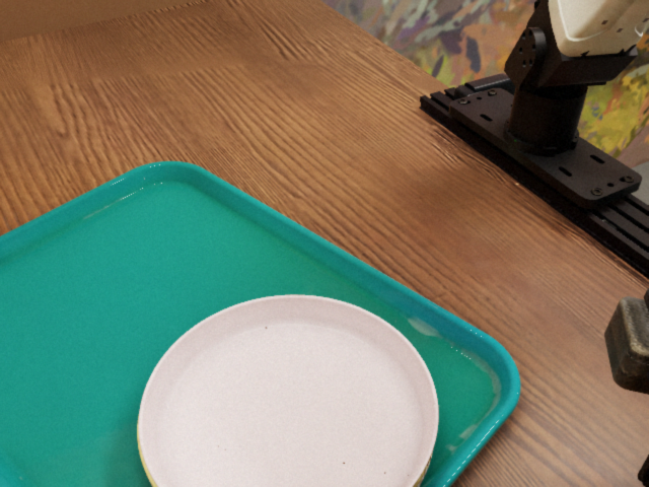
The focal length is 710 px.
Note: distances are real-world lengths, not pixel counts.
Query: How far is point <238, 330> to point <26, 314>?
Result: Roughly 6.8 inches
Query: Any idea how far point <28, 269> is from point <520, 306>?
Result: Roughly 15.8 inches
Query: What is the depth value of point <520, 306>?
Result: Roughly 22.3 inches
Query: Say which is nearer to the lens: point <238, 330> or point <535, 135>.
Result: Point <238, 330>
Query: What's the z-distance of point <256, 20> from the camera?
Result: Roughly 38.7 inches
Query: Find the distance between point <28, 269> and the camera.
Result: Roughly 23.1 inches
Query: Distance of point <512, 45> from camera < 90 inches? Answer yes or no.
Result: Yes
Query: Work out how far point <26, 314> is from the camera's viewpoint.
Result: Roughly 21.6 inches
